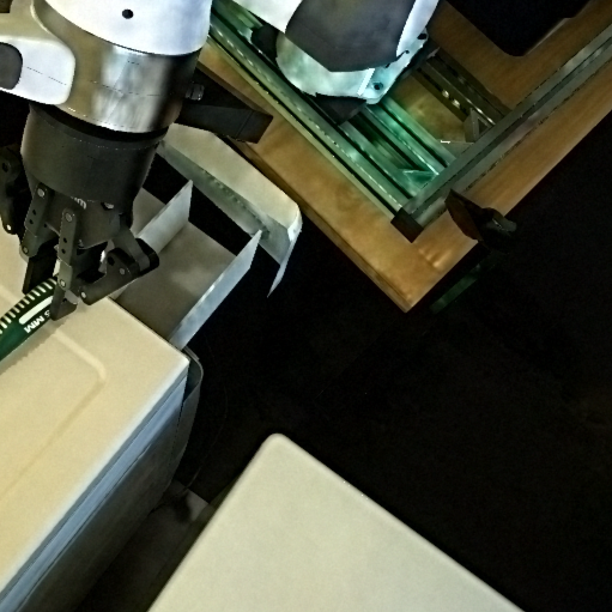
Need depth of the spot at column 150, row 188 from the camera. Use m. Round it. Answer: 1.6 metres or so.
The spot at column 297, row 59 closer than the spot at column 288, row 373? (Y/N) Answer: Y.
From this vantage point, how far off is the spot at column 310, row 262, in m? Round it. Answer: Depth: 1.7 metres.
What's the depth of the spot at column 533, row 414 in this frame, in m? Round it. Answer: Its depth is about 1.7 metres.
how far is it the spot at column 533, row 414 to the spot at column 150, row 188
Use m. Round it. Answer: Around 1.1 metres, point to point.
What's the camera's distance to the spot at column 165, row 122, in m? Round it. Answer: Around 0.4 metres.
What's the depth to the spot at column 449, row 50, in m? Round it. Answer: I'd say 1.0 metres.
